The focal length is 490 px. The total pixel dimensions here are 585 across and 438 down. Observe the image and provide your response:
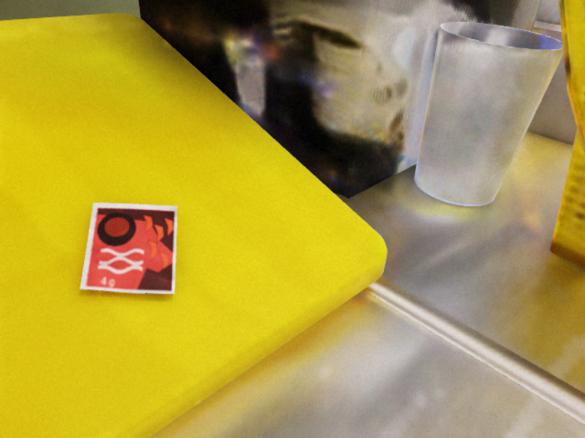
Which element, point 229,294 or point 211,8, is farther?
point 211,8

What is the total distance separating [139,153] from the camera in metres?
0.323

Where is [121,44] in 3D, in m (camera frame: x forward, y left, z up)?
(0.421, 0.149, 0.152)

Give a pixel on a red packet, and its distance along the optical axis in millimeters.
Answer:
(126, 260), 251 millimeters

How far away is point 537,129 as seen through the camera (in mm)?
637

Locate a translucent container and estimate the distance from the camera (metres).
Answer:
[500, 86], 0.382 metres

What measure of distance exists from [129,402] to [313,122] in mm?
281

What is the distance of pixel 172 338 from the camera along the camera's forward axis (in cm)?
23.2

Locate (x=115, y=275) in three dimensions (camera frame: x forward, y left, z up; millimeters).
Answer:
(244, 89, -28)

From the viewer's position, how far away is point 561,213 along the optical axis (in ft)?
1.212

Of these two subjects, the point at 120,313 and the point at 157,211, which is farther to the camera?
the point at 157,211

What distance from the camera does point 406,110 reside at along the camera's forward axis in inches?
17.77

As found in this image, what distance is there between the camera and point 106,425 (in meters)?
0.197

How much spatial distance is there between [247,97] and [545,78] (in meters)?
0.249

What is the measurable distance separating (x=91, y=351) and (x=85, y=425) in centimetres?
3.3

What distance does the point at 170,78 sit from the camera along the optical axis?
15.80 inches

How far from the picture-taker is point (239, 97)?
0.450 m

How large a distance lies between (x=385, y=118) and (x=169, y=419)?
1.010 ft

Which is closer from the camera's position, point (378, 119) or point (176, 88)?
point (176, 88)
